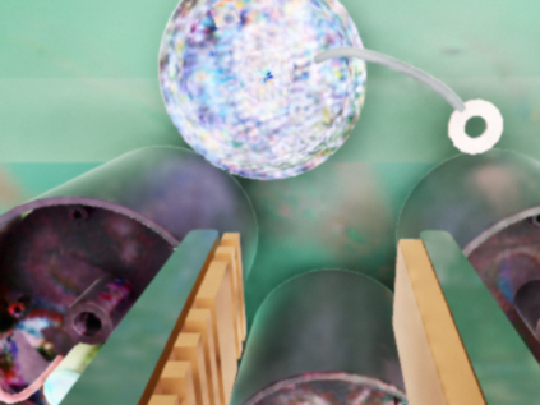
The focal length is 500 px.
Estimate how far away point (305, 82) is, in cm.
18.7
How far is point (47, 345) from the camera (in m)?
0.167
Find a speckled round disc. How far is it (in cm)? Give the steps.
Pixel: (247, 55)
Edge pixels: (264, 178), (361, 39)
Apparent span = √((361 − 264)² + (178 − 39)²) = 169 px
Actual span ≈ 6.0 cm
Distance from the camera = focal length × actual span ÷ apparent span = 500 × 6.0 ÷ 169 = 17.8 cm
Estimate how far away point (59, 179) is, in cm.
21.6
